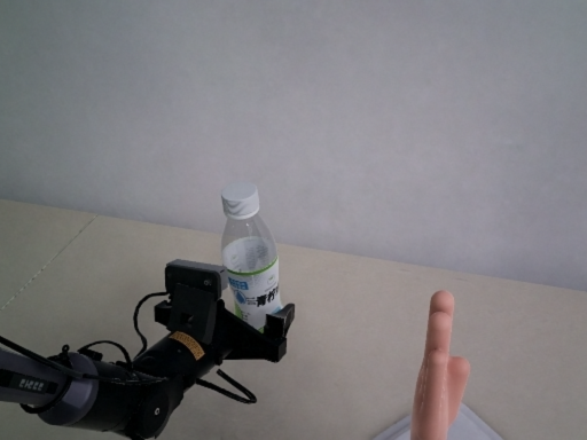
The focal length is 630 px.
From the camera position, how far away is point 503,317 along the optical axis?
0.809 metres

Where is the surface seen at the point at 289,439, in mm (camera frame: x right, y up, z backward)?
(-4, -243, -691)

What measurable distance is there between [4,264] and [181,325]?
0.498 metres

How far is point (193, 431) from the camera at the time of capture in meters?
0.711

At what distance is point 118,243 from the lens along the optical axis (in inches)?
40.04

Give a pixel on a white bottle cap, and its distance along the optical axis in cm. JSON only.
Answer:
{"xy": [236, 195], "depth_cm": 68.4}

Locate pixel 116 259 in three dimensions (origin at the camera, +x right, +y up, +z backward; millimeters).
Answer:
(-278, -62, -983)

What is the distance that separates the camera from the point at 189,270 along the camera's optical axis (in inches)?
25.11

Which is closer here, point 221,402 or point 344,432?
point 344,432

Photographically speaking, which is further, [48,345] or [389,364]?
[48,345]

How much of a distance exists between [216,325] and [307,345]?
178 mm

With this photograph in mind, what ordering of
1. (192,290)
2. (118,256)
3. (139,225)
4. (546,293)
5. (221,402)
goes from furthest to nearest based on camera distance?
1. (139,225)
2. (118,256)
3. (546,293)
4. (221,402)
5. (192,290)

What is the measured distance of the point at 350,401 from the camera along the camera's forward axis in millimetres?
725

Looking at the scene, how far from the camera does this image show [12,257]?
3.312 feet

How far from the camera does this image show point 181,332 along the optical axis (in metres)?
0.635

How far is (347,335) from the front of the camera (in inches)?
31.87

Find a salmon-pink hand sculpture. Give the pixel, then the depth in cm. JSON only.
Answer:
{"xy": [432, 409], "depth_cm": 46.2}

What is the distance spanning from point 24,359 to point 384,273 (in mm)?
563

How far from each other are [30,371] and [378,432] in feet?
1.300
